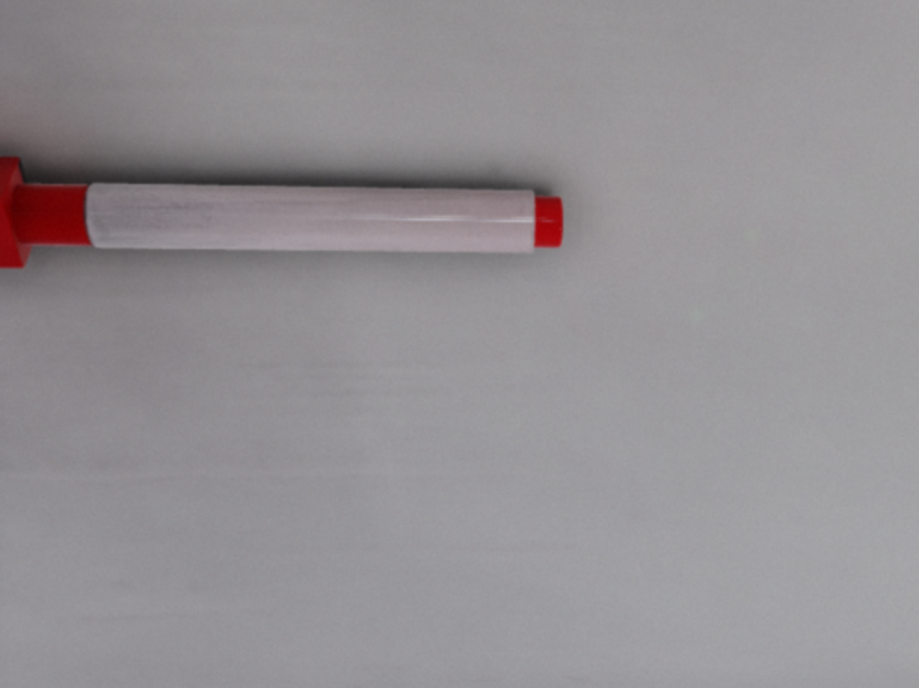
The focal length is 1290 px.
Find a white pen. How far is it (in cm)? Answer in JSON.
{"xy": [106, 216], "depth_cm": 19.1}
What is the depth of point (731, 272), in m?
0.22
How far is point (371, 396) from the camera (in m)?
0.23
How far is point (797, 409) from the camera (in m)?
0.24
